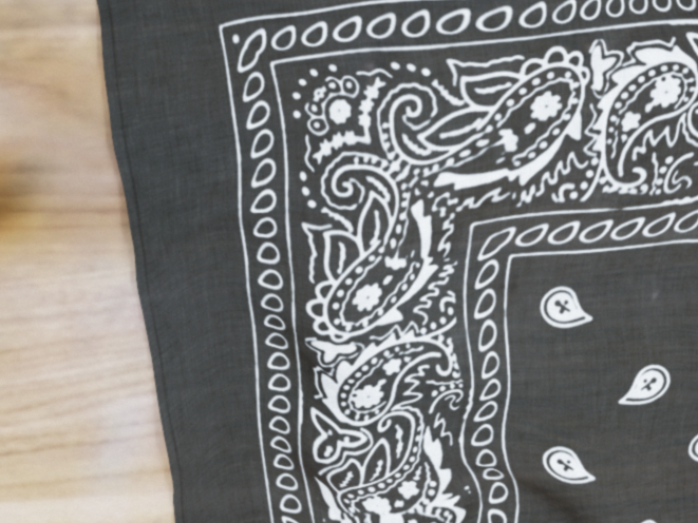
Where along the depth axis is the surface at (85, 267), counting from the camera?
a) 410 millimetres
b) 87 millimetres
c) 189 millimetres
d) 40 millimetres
a)
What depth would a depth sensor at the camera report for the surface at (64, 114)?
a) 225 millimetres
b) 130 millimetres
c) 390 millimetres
c)
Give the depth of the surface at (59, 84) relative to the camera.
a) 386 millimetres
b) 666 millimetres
a)
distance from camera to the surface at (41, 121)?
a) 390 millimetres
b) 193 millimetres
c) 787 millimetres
a)
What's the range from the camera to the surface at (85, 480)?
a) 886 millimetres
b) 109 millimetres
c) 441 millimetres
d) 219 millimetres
c)
